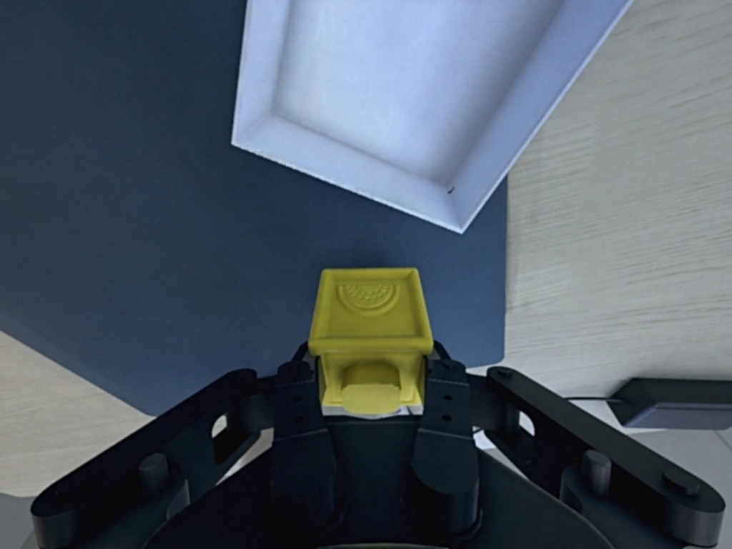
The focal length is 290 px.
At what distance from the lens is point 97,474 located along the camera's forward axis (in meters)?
0.063

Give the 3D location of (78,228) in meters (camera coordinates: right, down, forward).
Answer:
(-0.174, -0.028, 0.177)

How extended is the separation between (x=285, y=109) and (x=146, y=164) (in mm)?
81

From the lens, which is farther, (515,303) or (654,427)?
(654,427)

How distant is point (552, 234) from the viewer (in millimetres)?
181

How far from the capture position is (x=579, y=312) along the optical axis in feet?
0.743

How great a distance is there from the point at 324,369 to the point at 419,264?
0.319 ft

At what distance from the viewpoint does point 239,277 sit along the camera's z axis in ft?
0.662

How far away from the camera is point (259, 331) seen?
24.0 centimetres

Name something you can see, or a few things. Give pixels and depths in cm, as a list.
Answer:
- power adapter (658,399): 26.6 cm
- yellow block (351,311): 13.6 cm

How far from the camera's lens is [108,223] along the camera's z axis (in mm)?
175

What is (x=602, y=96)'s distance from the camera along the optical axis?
13.3cm

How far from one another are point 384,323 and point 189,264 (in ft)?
0.473

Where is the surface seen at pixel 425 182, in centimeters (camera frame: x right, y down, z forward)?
(3.1, -4.7, 15.0)

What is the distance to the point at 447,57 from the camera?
12.2 centimetres

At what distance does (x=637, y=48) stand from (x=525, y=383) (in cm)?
14.6

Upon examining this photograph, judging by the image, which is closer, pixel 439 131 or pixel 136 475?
pixel 136 475

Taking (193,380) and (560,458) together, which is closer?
(560,458)
